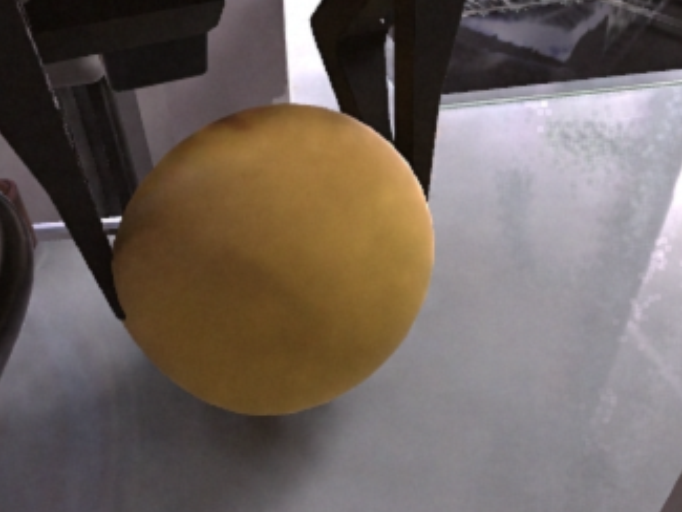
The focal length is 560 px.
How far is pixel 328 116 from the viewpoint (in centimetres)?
13.0

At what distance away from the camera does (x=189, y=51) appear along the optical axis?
22.7 cm

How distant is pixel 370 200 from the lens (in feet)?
0.381

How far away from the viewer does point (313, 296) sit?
0.346 feet

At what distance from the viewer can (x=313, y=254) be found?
106mm

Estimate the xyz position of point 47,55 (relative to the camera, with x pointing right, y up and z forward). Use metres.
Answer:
(-0.083, 0.054, 0.154)

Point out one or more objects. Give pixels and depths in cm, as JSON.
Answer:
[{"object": "round yellow fruit", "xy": [322, 242], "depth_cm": 10.7}]

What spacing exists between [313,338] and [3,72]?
0.076 meters

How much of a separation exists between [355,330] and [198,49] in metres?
0.162

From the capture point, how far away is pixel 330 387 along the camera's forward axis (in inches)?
4.58

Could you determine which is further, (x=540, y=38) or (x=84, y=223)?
(x=540, y=38)

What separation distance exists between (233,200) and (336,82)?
0.274ft

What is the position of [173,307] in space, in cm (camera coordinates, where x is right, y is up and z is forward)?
(-3.7, -1.1, 11.5)

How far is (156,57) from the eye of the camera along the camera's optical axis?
0.727ft

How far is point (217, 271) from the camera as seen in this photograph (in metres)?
0.104

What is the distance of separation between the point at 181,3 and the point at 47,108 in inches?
2.48
